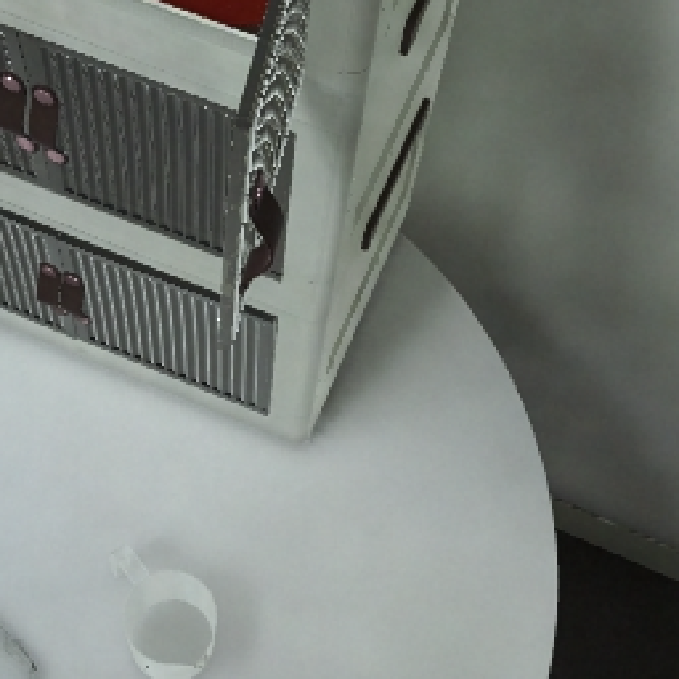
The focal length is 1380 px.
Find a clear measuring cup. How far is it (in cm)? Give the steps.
Location: (181, 616)
Edges: (122, 619), (214, 601)
Size in pixels = sqrt((214 - 122)^2 + (619 - 601)^2) = 94 px
Actual size: about 7.9 cm
Distance from the camera = focal length * actual size / size in pixels = 1380 * 7.9 / 94 = 116.0 cm
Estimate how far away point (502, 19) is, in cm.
120.3
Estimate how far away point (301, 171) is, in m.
0.91
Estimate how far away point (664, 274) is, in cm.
141.3
